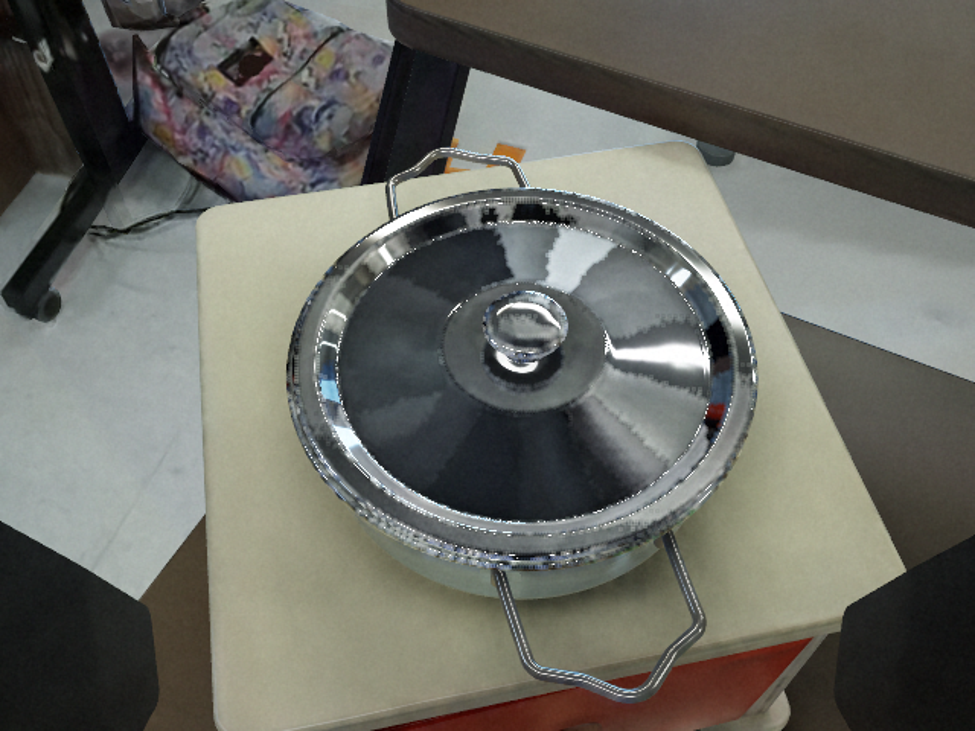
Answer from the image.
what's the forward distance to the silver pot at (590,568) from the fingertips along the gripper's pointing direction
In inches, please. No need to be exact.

3 in

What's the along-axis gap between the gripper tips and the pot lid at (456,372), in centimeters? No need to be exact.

10 cm

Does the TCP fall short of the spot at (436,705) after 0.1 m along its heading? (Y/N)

N

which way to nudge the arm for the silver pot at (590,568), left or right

right

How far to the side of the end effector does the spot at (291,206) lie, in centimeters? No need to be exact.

6 cm to the left

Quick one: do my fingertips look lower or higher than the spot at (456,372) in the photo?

lower

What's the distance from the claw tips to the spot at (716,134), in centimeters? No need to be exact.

21 cm

